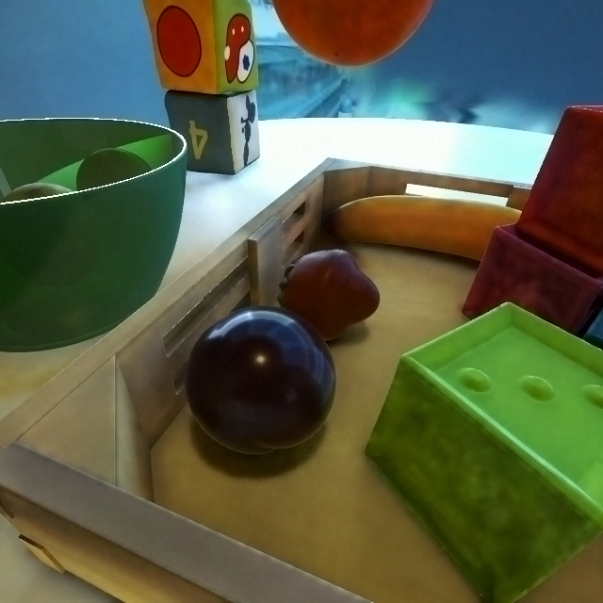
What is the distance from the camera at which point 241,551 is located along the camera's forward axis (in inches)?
2.64

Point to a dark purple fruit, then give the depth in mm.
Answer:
(264, 382), 108 mm

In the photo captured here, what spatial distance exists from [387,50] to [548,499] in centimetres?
16.5

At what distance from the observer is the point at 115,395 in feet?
0.313

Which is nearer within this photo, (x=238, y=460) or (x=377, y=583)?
(x=377, y=583)

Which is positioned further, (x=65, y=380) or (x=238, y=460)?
(x=238, y=460)

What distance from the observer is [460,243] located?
0.809ft

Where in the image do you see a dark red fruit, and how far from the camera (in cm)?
(334, 277), 16.7 cm

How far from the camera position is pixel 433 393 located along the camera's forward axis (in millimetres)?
102

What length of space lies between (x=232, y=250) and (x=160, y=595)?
0.119 meters

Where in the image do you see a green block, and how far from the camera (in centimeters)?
[474,468], 9.4 centimeters

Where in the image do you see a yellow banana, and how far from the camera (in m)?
(438,223), 0.248 m

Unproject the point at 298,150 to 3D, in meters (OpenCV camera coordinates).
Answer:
(-0.005, -0.218, 0.527)

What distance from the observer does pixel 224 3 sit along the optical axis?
334 millimetres

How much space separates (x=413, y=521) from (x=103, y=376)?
0.106 meters

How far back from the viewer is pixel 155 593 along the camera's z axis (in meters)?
0.079

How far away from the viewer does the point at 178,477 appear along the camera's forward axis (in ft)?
0.419

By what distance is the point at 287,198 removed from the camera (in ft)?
0.704

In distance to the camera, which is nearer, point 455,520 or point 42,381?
point 455,520

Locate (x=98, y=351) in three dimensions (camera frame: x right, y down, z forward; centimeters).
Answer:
(-6.0, 1.5, 10.7)

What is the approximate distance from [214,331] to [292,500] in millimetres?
63
